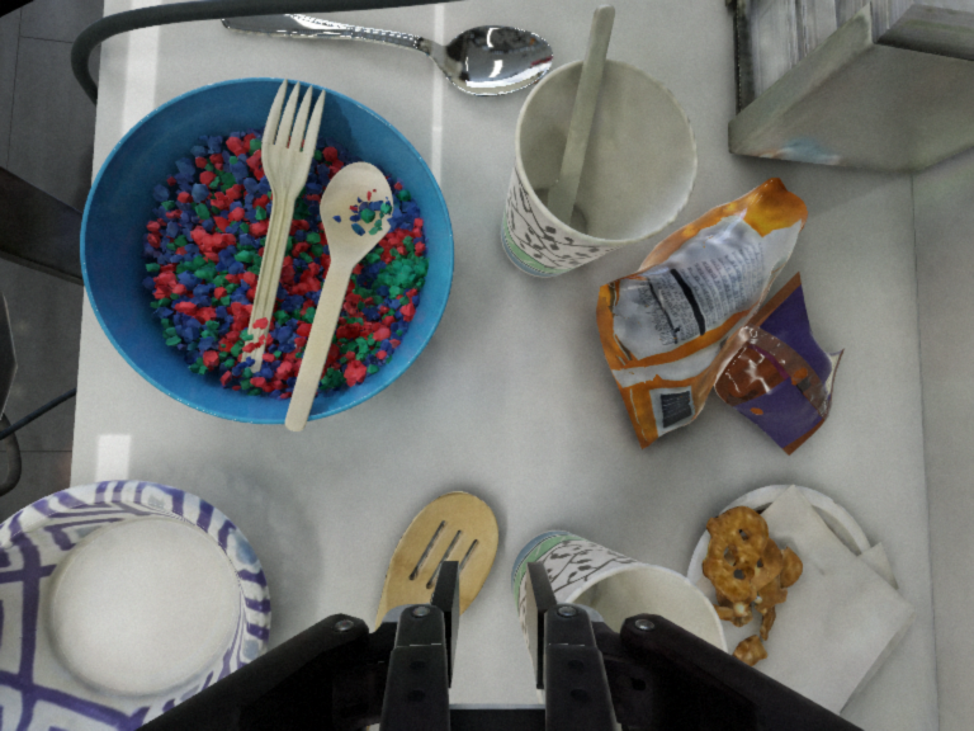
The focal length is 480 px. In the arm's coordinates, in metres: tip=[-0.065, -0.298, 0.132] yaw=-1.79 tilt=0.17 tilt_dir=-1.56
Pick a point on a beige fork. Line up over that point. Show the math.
Beige fork: pixel (293, 171)
Going straight down, the gripper lands at: (455, 504)
Gap right in the image ≈ -0.089 m
Gap up in the image ≈ 0.180 m
Image right, in the arm's axes = (cos(yaw), sin(yaw)) = (cos(-1.79), sin(-1.79)) = (-0.217, -0.976)
Image up, in the arm's axes = (-sin(yaw), cos(yaw)) = (0.976, -0.217)
Move = gap right * image right + gap up * image up = -0.089 * (-0.217, -0.976) + 0.180 * (0.976, -0.217) = (0.195, 0.048) m
Target = tip + move = (-0.065, -0.298) + (0.195, 0.048) = (0.130, -0.250) m
Distance to move = sqrt(0.195^2 + 0.048^2) = 0.201 m
Already lined up (within 0.02 m)? 0.201 >= 0.02, so no
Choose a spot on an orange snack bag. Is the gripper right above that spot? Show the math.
Orange snack bag: pixel (707, 306)
Going straight down, the gripper lands at: (455, 504)
Gap right in the image ≈ 0.138 m
Gap up in the image ≈ 0.119 m
Image right, in the arm's axes = (cos(yaw), sin(yaw)) = (cos(-1.79), sin(-1.79)) = (-0.217, -0.976)
Image up, in the arm's axes = (-sin(yaw), cos(yaw)) = (0.976, -0.217)
Move = gap right * image right + gap up * image up = 0.138 * (-0.217, -0.976) + 0.119 * (0.976, -0.217) = (0.086, -0.161) m
Target = tip + move = (-0.065, -0.298) + (0.086, -0.161) = (0.021, -0.459) m
Distance to move = sqrt(0.086^2 + (-0.161)^2) = 0.183 m
Lined up (within 0.02 m)? 0.183 >= 0.02, so no
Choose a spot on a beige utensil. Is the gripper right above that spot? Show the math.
Beige utensil: pixel (362, 182)
Going straight down, the gripper lands at: (455, 504)
Gap right in the image ≈ -0.057 m
Gap up in the image ≈ 0.187 m
Image right, in the arm's axes = (cos(yaw), sin(yaw)) = (cos(-1.79), sin(-1.79)) = (-0.217, -0.976)
Image up, in the arm's axes = (-sin(yaw), cos(yaw)) = (0.976, -0.217)
Move = gap right * image right + gap up * image up = -0.057 * (-0.217, -0.976) + 0.187 * (0.976, -0.217) = (0.195, 0.015) m
Target = tip + move = (-0.065, -0.298) + (0.195, 0.015) = (0.130, -0.283) m
Distance to move = sqrt(0.195^2 + 0.015^2) = 0.196 m
Lined up (within 0.02 m)? 0.196 >= 0.02, so no
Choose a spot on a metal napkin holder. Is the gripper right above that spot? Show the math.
Metal napkin holder: pixel (918, 125)
Going straight down, the gripper lands at: (455, 504)
Gap right in the image ≈ 0.302 m
Gap up in the image ≈ 0.248 m
Image right, in the arm's axes = (cos(yaw), sin(yaw)) = (cos(-1.79), sin(-1.79)) = (-0.217, -0.976)
Image up, in the arm's axes = (-sin(yaw), cos(yaw)) = (0.976, -0.217)
Move = gap right * image right + gap up * image up = 0.302 * (-0.217, -0.976) + 0.248 * (0.976, -0.217) = (0.177, -0.349) m
Target = tip + move = (-0.065, -0.298) + (0.177, -0.349) = (0.112, -0.647) m
Distance to move = sqrt(0.177^2 + (-0.349)^2) = 0.391 m
Lined up (within 0.02 m)? 0.391 >= 0.02, so no
